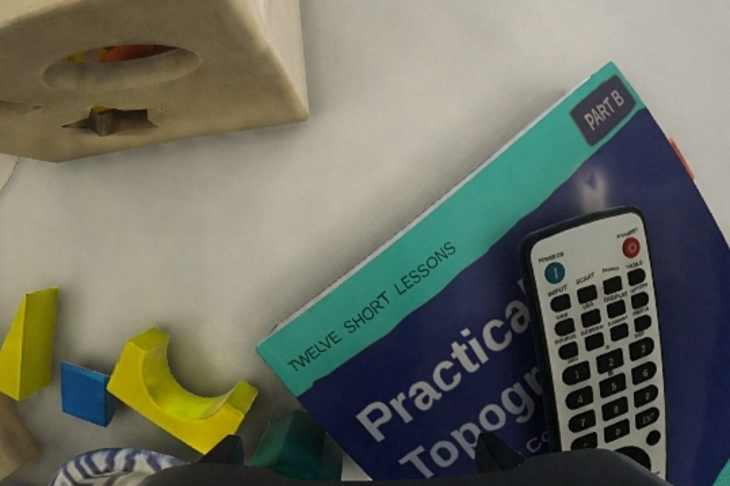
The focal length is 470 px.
Before grasping the remote control, should you move the gripper right? True or false?
Answer:
True.
Pixel (33, 307): lateral and vertical shift needed to align the TCP, in m?
Answer:
0.159 meters to the left / 0.009 meters up.
L/R offset to pixel (29, 114) from the tips, in m?
Answer:
0.111 meters to the left.
Vertically, in the tool's frame, how far is it from the tool tip's line to the remote control, in m?
Answer:
0.036 meters up.
Sideways distance, fingertips to the yellow block at (202, 427), in m?
Answer:
0.066 meters to the left.
would 0.03 meters of forward travel leave the gripper short of the yellow block at (202, 427)
True or false?
Answer:
True.
